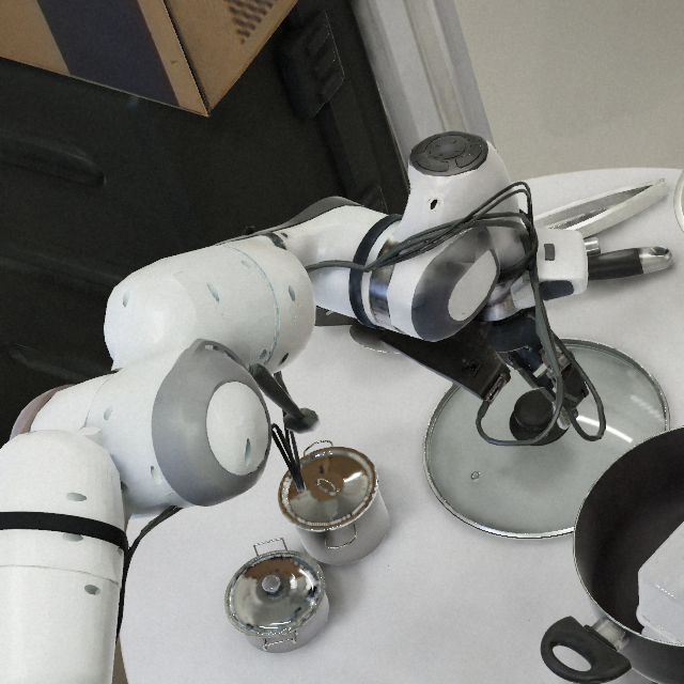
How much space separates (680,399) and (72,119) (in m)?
0.757

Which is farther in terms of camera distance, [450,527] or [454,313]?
[450,527]

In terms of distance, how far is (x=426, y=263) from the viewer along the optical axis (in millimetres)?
2068

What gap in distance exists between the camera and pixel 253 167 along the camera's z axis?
2808mm

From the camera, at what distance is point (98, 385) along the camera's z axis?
1802mm

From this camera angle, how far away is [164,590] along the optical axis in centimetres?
240.6

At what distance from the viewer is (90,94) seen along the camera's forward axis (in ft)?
8.645

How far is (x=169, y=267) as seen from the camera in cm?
184.7

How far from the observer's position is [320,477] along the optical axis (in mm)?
2357

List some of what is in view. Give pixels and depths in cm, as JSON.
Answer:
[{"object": "shiny round lid", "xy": [262, 595], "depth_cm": 231.4}, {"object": "small short pot", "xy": [271, 646], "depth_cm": 231.3}, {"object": "black cooking spoon", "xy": [616, 264], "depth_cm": 249.8}, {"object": "round metal lid", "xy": [348, 473], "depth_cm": 235.2}]

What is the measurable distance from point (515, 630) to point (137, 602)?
0.388 m

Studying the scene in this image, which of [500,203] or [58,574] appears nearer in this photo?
[58,574]

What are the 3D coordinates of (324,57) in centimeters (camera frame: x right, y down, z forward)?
(-2.0, -33.0, 281.6)

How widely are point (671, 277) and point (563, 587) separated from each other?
388 mm

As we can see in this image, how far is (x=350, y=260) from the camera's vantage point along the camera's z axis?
6.901 feet

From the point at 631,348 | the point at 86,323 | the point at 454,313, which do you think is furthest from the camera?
the point at 86,323

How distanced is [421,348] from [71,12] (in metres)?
0.594

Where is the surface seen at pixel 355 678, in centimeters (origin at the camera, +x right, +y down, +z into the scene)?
(1.3, 31.5, 228.3)
